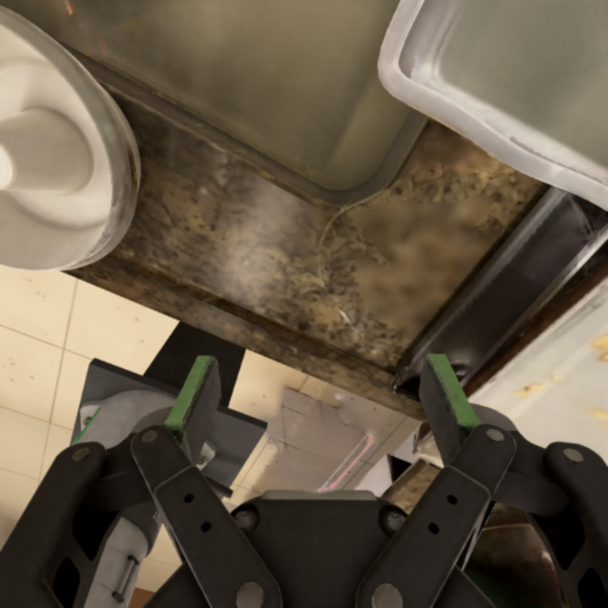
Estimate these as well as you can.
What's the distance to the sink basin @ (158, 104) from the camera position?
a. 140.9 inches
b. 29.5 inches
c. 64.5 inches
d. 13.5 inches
d.
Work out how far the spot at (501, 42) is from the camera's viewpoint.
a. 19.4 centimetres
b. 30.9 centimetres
a.
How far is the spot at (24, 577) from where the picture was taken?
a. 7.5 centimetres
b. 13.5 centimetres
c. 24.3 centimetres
a.
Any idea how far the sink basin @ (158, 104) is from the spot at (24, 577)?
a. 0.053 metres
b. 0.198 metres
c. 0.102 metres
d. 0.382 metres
d.
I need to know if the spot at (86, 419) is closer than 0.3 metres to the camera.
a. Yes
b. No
b.
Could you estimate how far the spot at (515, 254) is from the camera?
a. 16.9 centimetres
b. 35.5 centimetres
b.
